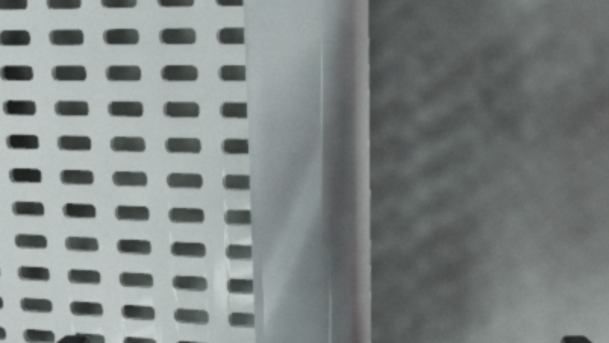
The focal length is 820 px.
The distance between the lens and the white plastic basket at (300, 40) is 10.3 cm.
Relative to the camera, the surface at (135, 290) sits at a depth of 23.2 cm.
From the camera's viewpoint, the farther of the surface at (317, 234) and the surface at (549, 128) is the surface at (549, 128).
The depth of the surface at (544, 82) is 20.0 cm.
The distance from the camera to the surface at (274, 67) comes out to 10.4 cm.
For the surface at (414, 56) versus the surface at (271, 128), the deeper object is the surface at (414, 56).
